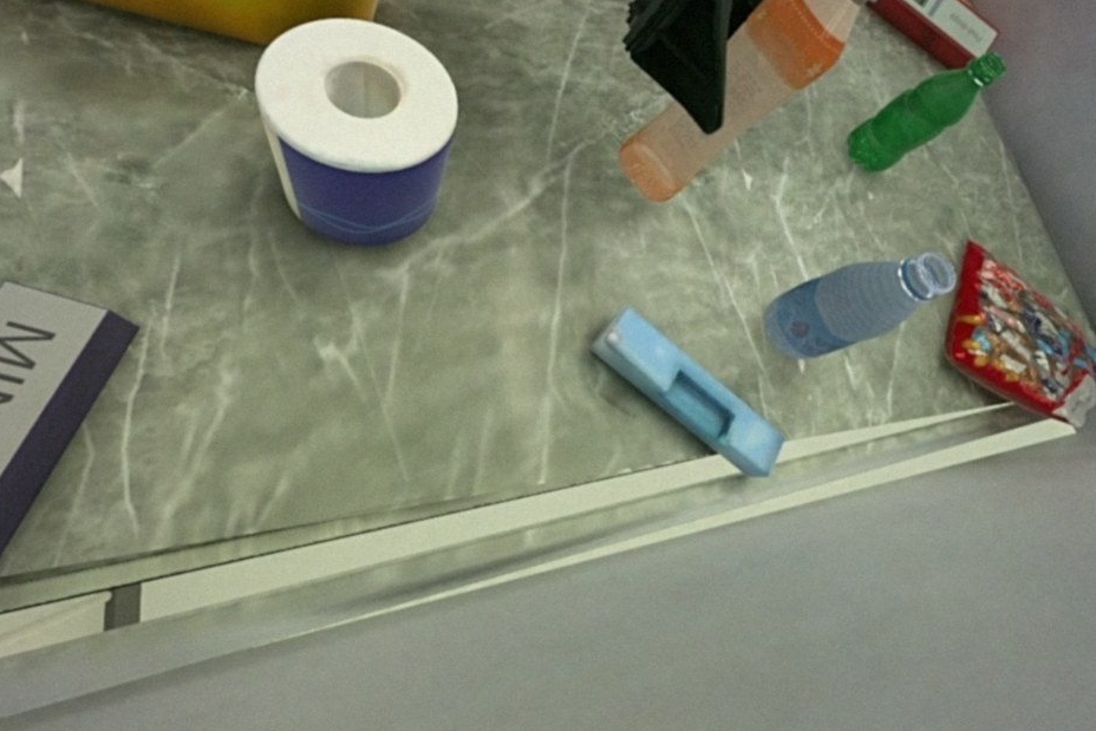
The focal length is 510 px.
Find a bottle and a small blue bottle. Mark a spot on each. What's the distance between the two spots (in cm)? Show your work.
Bottle: at (659, 154), depth ≈ 39.5 cm
Small blue bottle: at (878, 287), depth ≈ 37.4 cm
Offset in the image plane ≈ 18.9 cm
Depth offset = 39.5 − 37.4 = 2.1 cm
Distance = √(offset in the image plane² + depth offset²) = √(18.9² + 2.1²) = 19.0 cm
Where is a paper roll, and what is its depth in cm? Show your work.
Location: (371, 141)
Edge pixels: (274, 157), (458, 98)
Span in pixels = √((458 − 274)² + (157 − 98)²) = 193 px
True span ≈ 10.9 cm
Depth = focal length × true span / span in pixels = 510 × 10.9 / 193 = 28.8 cm
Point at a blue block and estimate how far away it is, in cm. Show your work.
Location: (718, 417)
Edge pixels: (606, 324), (775, 462)
Span in pixels = √((775 − 606)² + (462 − 324)²) = 218 px
True span ≈ 17.2 cm
Depth = focal length × true span / span in pixels = 510 × 17.2 / 218 = 40.2 cm
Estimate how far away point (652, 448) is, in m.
0.40
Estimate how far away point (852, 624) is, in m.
0.22
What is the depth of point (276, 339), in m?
0.33
